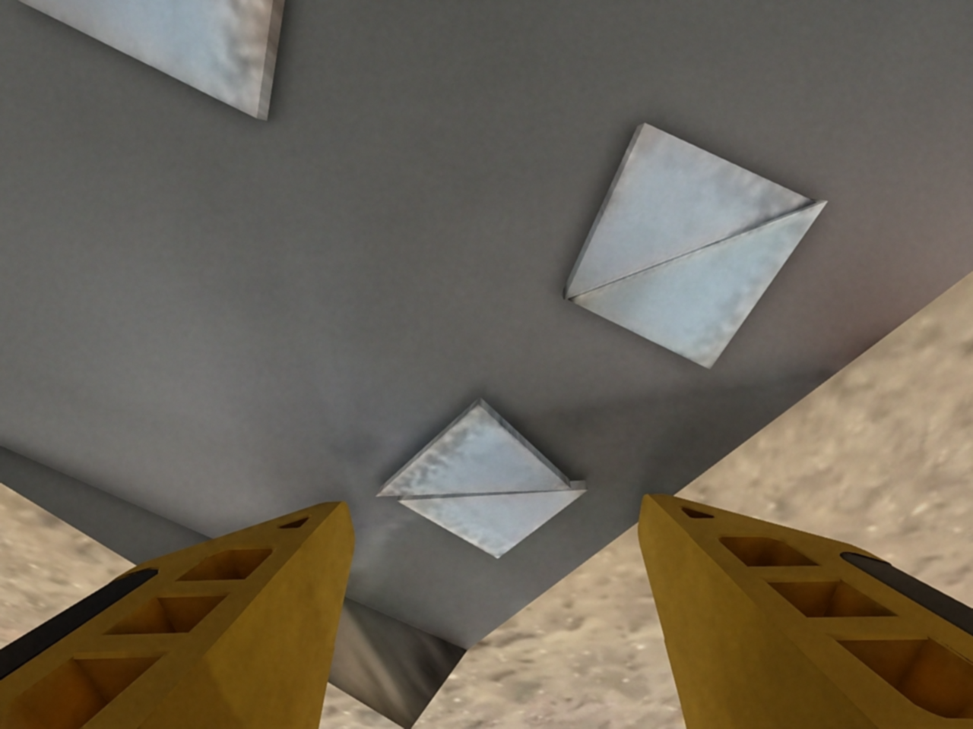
[INFO] point (476,636) offset from gripper (L/R): left 0.5cm
[INFO] end effector to point (476,636) axial: 0.5cm
[INFO] up-down alignment to point (476,636), tool frame: down 5.9cm
